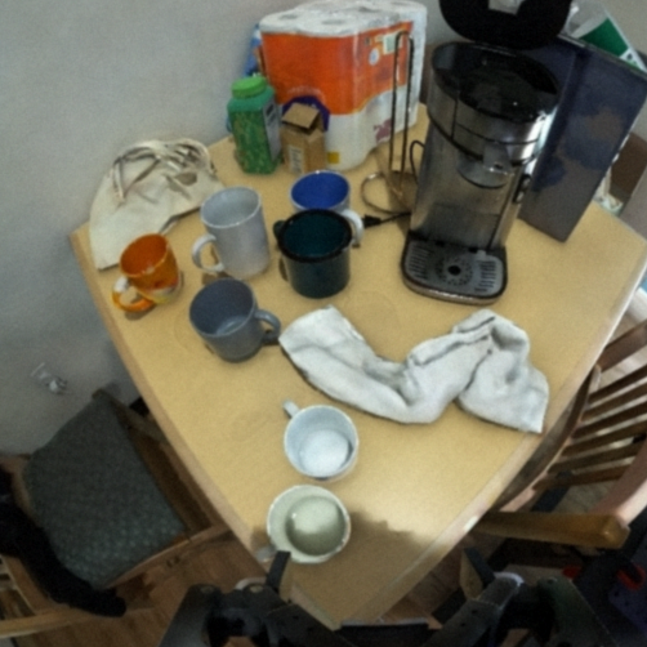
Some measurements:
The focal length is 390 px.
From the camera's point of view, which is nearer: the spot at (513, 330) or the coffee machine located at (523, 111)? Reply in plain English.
That's the coffee machine located at (523, 111).
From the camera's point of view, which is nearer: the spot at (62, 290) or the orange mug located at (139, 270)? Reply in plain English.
That's the orange mug located at (139, 270).
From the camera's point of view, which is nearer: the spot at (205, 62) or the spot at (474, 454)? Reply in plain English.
That's the spot at (474, 454).
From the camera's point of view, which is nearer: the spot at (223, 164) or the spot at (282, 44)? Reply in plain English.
That's the spot at (282, 44).
